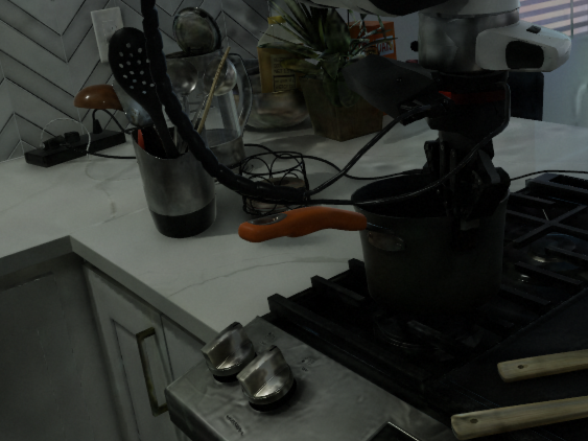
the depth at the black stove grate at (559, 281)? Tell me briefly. Roughly 32.1 inches.
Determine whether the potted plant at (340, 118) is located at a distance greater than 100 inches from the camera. No.
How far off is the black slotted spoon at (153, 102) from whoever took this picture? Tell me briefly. Roughly 40.0 inches.
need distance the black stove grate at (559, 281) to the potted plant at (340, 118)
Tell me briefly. 31.9 inches or so.
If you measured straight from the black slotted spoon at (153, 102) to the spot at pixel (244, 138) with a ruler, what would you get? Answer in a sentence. I'd say 27.4 inches.
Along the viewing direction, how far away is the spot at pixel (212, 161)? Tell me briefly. Depth: 18.9 inches.
